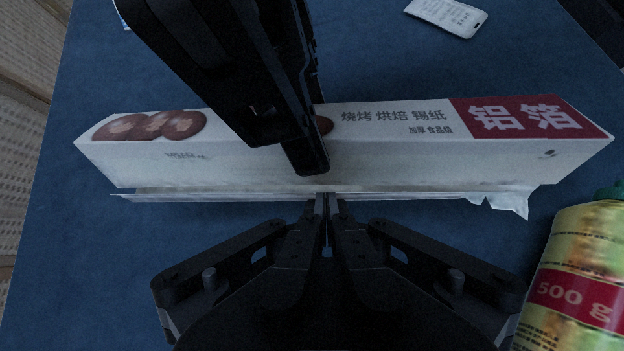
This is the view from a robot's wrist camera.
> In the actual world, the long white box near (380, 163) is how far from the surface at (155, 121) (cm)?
15.6 cm
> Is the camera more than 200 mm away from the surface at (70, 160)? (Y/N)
Y
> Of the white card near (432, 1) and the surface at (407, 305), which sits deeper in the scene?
the white card near (432, 1)
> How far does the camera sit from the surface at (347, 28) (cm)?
30.6 cm
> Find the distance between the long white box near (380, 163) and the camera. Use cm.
13.7 cm
